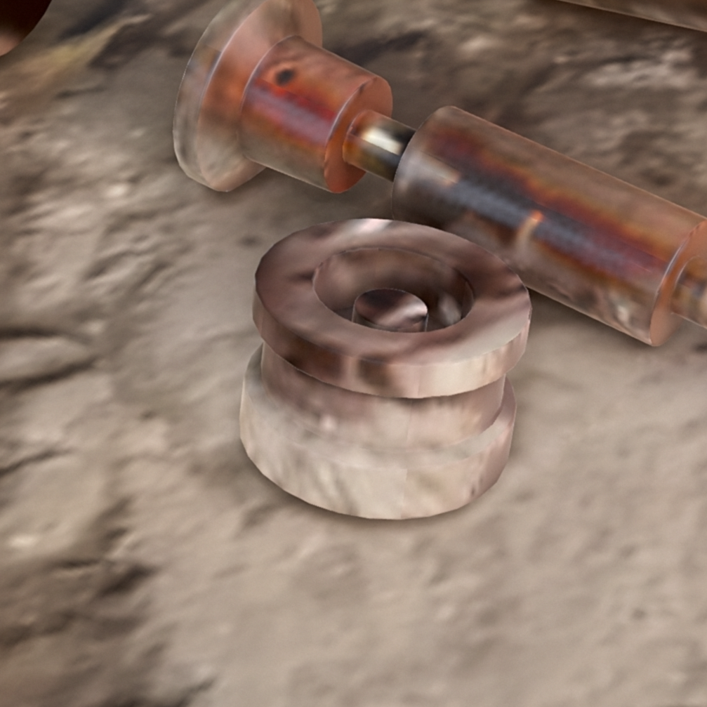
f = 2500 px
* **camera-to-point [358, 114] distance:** 103.3 cm
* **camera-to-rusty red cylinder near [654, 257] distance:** 96.2 cm
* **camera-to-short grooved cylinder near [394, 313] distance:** 91.5 cm
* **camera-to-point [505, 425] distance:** 92.6 cm
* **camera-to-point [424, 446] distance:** 90.1 cm
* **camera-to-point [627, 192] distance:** 98.2 cm
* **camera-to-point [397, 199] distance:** 101.1 cm
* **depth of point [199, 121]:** 102.7 cm
